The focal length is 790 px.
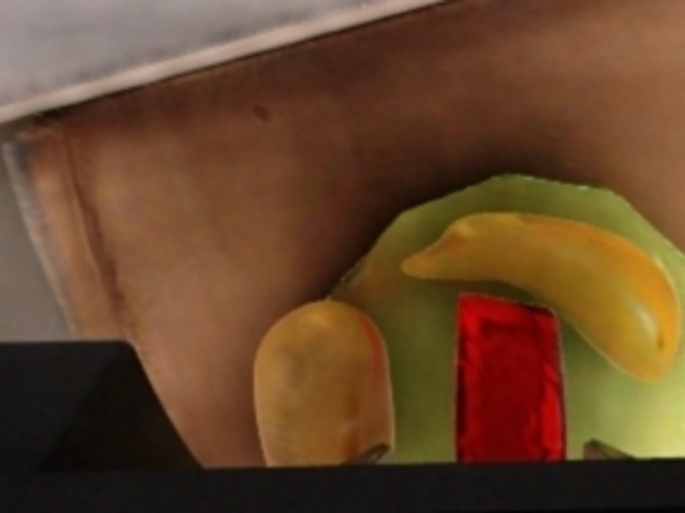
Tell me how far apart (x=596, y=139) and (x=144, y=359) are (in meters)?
0.120

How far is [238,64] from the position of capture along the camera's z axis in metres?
0.190

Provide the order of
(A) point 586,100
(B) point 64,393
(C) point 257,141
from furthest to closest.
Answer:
(C) point 257,141
(A) point 586,100
(B) point 64,393

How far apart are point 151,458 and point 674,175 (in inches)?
5.77

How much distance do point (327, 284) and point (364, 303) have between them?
0.56 inches

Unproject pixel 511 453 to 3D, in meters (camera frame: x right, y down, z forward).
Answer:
(0.034, 0.038, 0.156)

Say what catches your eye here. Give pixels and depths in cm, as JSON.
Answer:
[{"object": "yellow banana", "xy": [603, 264], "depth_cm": 15.8}]

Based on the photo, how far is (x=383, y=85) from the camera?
18.5 centimetres

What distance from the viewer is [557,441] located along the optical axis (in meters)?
0.156

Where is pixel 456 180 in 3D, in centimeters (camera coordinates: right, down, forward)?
(2.7, -1.8, 18.6)

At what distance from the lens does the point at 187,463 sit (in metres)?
0.067

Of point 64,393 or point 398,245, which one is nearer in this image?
point 64,393

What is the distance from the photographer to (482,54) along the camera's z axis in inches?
6.95

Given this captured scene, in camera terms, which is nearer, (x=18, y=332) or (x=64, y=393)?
(x=64, y=393)

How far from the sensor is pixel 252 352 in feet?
0.668

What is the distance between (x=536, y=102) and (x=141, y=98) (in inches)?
3.64

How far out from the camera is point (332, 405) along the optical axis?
17.0 cm

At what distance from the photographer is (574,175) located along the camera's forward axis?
178 millimetres
